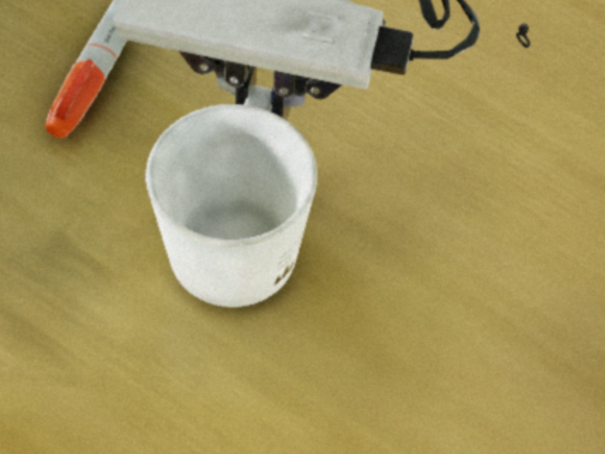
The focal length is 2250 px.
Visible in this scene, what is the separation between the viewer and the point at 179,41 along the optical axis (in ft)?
3.73

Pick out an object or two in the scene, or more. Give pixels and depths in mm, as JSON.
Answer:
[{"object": "white cup", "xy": [247, 223], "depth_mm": 1332}]

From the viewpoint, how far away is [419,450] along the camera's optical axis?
4.141 feet

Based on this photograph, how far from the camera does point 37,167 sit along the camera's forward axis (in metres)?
1.36

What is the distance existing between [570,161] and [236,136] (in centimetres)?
21.8

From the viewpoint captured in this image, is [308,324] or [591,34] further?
[591,34]

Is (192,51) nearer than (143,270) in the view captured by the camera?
Yes

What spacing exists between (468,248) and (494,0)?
191mm

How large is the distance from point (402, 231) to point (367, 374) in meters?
0.10

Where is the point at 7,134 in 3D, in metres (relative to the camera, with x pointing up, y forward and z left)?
(0.057, 1.377, 0.181)

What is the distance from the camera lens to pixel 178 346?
129.7 centimetres

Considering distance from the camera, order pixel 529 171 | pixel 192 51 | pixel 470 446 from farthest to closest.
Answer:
pixel 529 171, pixel 470 446, pixel 192 51

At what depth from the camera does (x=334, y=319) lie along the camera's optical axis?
1.31 meters

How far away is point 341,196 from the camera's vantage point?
4.450 ft

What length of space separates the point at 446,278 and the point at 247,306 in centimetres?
11.9

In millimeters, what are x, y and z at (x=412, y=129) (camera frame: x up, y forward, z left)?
(60, 1385, -68)

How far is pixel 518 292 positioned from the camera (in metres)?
1.32

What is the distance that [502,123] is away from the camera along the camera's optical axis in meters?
1.39
